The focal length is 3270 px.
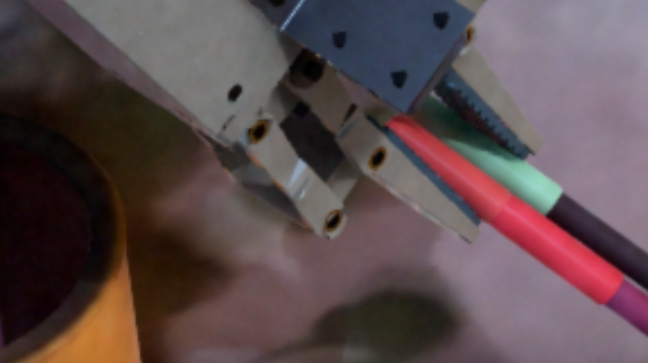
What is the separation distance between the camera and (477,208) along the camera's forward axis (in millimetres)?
834

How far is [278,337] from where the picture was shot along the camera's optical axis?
96.3cm

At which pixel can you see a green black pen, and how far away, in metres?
(543, 195), 0.836 metres

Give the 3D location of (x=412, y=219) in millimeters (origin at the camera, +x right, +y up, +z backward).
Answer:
(25, -11, -926)

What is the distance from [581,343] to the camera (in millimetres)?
959

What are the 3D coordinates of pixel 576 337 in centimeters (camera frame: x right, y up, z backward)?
(7.4, -4.6, -95.7)

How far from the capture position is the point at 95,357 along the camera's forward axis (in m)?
0.857

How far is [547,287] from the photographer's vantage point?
0.943 metres

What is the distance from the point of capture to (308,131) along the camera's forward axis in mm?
786

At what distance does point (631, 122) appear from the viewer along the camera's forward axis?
894mm

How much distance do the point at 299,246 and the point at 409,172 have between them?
140 millimetres

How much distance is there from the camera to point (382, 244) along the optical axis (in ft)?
3.063
